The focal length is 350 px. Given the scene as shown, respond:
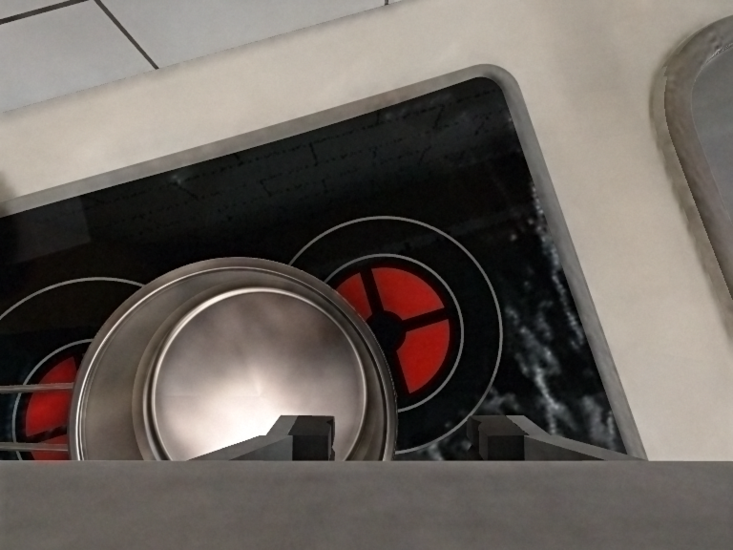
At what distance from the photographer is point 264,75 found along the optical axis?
147 millimetres

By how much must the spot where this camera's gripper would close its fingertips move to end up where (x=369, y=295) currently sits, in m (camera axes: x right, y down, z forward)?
(-0.008, -0.039, 0.038)

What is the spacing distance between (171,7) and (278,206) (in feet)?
0.247

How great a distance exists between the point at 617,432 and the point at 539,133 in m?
0.121

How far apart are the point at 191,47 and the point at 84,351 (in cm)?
12.6

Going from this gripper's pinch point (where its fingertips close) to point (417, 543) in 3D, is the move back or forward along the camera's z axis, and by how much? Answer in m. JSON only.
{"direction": "back", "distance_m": 0.067}

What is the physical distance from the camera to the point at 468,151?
0.464 ft

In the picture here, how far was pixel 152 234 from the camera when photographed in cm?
13.8

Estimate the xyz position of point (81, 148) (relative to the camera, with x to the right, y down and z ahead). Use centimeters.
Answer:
(-11.6, -5.1, 14.4)

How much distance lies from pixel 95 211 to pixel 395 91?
0.417 feet

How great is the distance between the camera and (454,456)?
0.437ft

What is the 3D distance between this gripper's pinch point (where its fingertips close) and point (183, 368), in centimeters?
8.6

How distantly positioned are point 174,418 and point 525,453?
12.0 centimetres

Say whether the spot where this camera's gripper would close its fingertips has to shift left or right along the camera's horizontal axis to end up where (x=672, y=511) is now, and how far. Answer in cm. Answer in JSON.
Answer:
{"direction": "right", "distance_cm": 2.2}

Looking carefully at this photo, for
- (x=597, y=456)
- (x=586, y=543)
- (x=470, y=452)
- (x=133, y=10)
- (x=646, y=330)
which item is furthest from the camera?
(x=646, y=330)

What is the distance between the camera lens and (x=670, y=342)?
0.463 feet

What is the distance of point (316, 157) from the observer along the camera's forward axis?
141mm

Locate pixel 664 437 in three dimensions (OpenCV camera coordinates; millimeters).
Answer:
(116, 64, 139)

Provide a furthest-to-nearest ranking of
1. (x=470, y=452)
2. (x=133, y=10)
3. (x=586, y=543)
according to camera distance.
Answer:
(x=133, y=10)
(x=470, y=452)
(x=586, y=543)

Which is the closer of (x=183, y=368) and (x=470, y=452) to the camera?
(x=470, y=452)

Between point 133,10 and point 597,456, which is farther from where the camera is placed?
point 133,10

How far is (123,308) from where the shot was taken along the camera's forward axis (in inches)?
4.24

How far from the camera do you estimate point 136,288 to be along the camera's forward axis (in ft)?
0.447

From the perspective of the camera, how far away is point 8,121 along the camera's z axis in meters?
0.144

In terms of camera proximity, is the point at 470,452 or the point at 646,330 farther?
the point at 646,330

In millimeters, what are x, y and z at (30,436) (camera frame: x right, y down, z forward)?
(-125, 60, 132)

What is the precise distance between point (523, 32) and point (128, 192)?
6.86 inches
